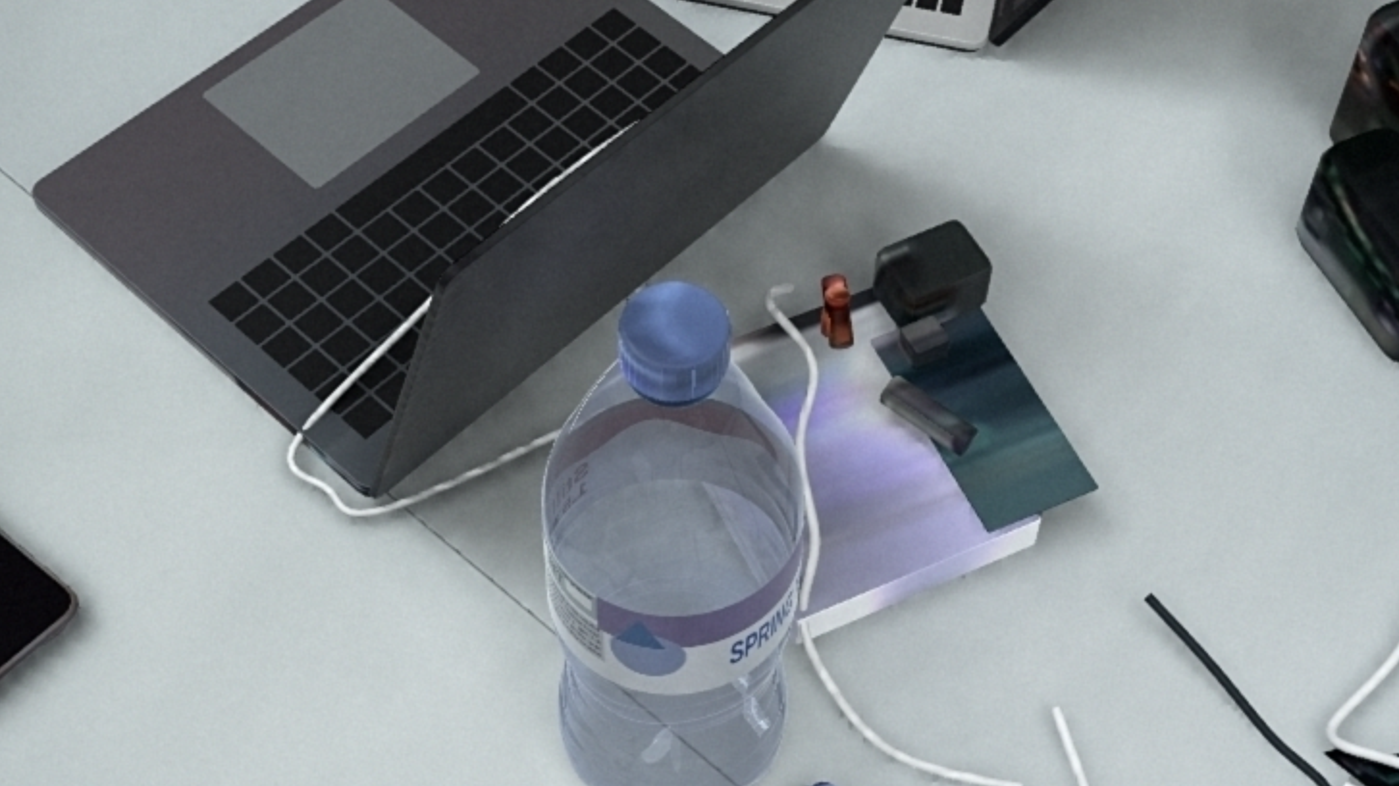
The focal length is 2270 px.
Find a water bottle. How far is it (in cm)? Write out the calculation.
Pixel: (696, 700)
Endpoints: (543, 551), (801, 551)
Apparent span = 801 - 543 = 258 px
Actual span ≈ 9.6 cm
Distance = focal length · actual span / apparent span = 2270 · 9.6 / 258 = 84.5 cm
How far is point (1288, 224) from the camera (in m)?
1.213
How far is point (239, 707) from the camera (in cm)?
100.3
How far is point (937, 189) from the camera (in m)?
1.207
